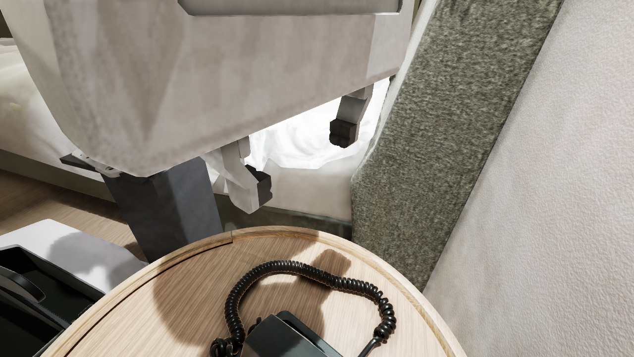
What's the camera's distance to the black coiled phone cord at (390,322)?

25 cm

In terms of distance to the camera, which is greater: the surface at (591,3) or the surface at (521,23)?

the surface at (521,23)

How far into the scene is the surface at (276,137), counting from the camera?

65 cm

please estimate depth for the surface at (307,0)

10 cm

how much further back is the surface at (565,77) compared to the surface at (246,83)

23 cm

